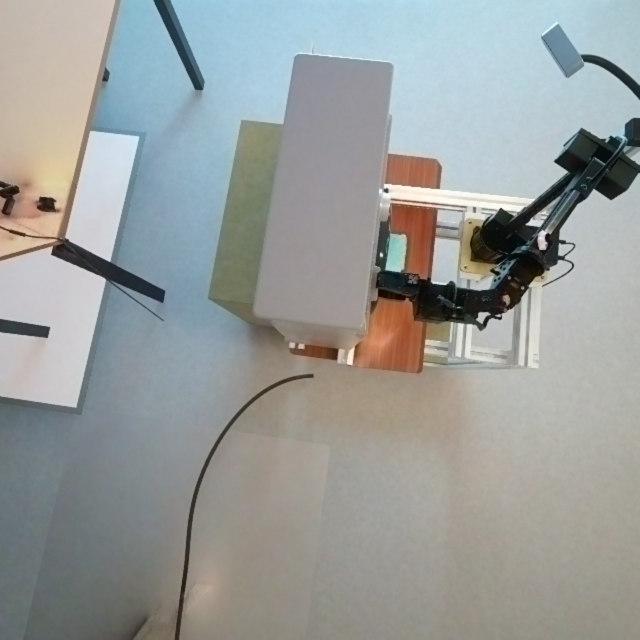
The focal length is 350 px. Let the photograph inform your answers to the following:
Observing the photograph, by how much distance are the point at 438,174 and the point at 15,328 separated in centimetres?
178.6

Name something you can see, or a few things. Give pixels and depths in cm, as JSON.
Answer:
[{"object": "grey washing machine", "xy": [329, 213], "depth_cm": 45.7}]

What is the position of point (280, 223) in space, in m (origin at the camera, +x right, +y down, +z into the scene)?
(-0.052, -0.126, 0.457)

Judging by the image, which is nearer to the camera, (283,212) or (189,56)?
(283,212)

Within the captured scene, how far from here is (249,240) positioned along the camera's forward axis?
3.685ft

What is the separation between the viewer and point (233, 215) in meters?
1.137

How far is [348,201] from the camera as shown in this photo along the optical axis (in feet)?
1.507

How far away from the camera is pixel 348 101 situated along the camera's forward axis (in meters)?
0.481

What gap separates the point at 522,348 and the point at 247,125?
1.093 metres

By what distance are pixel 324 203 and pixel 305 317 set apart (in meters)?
0.154

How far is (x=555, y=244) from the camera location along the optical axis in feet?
2.725

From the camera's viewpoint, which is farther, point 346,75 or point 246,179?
point 246,179

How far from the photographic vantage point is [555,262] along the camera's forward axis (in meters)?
0.825

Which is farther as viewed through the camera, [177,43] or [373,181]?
[177,43]

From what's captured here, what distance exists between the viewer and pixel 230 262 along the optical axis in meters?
1.114

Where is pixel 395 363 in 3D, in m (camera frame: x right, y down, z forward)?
(0.197, 0.113, 0.908)

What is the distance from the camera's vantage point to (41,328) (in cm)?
164.0

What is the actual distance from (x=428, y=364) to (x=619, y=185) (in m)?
1.089
